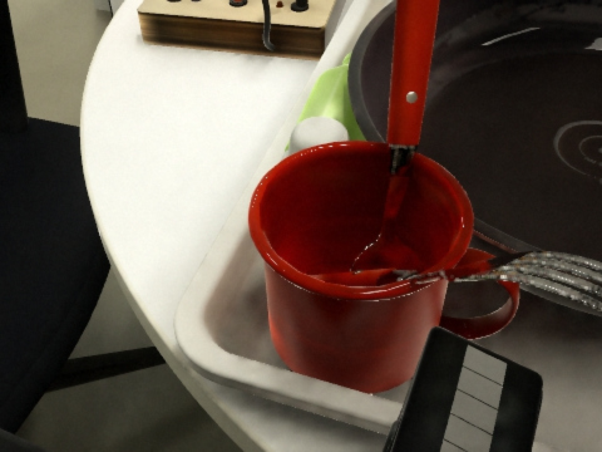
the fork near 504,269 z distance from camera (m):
0.207
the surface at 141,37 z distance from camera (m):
0.544
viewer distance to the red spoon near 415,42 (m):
0.285
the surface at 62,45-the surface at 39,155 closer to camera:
surface at 39,155
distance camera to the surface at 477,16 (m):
0.489
